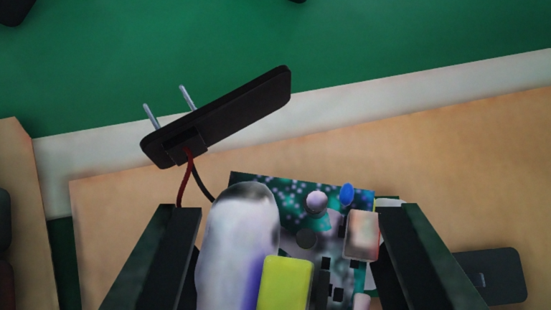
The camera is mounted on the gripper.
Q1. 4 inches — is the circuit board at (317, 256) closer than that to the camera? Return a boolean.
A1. False

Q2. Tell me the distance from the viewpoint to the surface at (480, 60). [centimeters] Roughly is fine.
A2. 26 centimeters

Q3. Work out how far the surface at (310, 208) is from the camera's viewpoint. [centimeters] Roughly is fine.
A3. 13 centimeters

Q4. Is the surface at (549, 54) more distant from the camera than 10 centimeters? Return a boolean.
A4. True

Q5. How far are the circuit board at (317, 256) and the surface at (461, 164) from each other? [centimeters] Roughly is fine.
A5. 14 centimeters

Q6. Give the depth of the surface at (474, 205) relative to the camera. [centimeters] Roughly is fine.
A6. 24 centimeters

